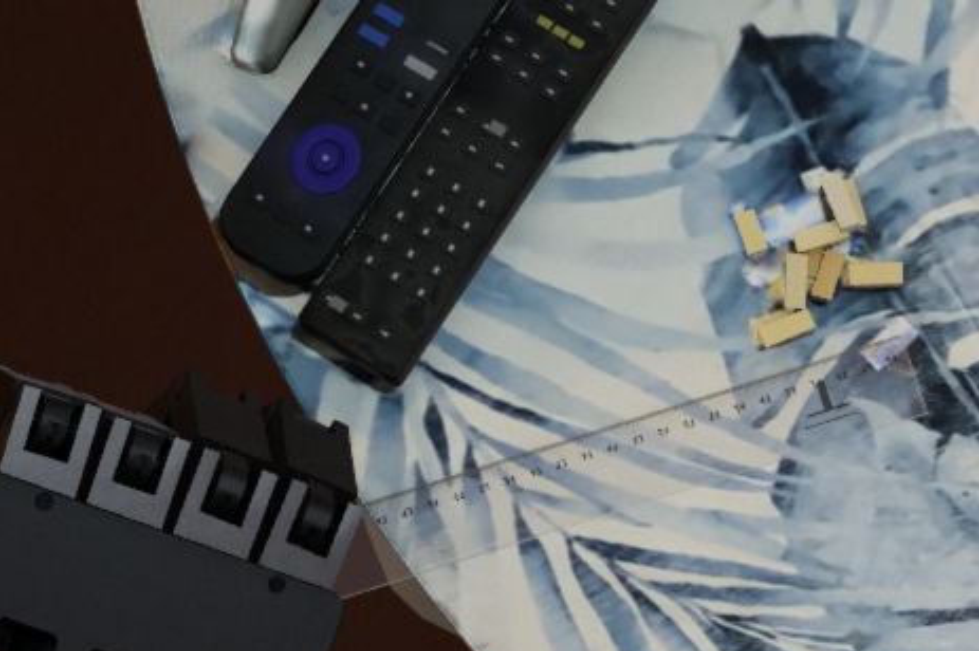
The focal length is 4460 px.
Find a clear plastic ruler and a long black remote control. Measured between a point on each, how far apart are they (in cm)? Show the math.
Clear plastic ruler: pixel (711, 423), depth ~ 153.6 cm
Long black remote control: pixel (430, 273), depth ~ 153.1 cm
Offset in the image plane ~ 10.9 cm
Depth offset = 153.6 - 153.1 = 0.5 cm
Straight-line distance = sqrt(offset in the image plane**2 + depth offset**2) = sqrt(10.9**2 + 0.5**2) = 10.9 cm
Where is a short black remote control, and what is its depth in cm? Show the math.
Location: (407, 81)
Opposite edges: (304, 82), (406, 152)
Span in the image = sqrt((406 - 304)**2 + (152 - 82)**2) = 124 px
True span ~ 4.3 cm
Depth = focal length * true span / span in the image = 4460 * 4.3 / 124 = 154.7 cm
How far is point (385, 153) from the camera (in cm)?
153.5
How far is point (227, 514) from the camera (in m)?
1.392
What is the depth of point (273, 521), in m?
1.395
